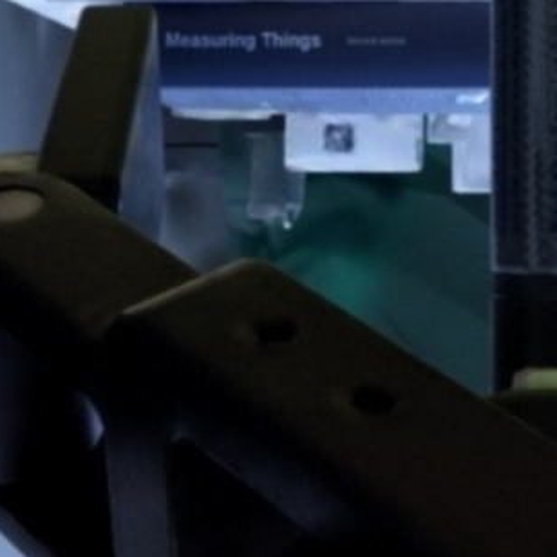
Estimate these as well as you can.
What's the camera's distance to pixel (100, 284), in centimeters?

10.8cm

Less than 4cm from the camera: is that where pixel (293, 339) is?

no

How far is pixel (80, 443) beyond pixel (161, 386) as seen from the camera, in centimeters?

2.8cm

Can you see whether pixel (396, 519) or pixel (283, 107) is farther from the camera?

pixel (283, 107)

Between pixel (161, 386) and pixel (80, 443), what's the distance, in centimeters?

3.0cm

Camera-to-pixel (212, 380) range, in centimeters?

9.2cm

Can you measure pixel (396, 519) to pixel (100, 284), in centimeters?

3.4cm

